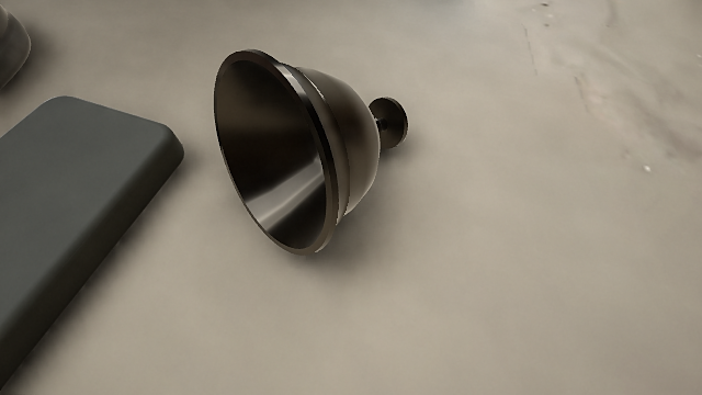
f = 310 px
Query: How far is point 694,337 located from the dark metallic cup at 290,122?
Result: It's about 13.0 cm.
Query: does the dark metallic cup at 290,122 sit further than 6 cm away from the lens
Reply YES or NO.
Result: YES.
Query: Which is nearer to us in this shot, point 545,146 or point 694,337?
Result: Point 694,337 is the nearer one.
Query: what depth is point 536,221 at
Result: Its depth is about 10.2 cm.
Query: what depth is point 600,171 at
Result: Depth: 11.2 cm.
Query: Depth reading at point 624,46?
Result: Point 624,46 sits about 14.9 cm away.
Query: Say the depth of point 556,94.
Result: Approximately 13.2 cm.
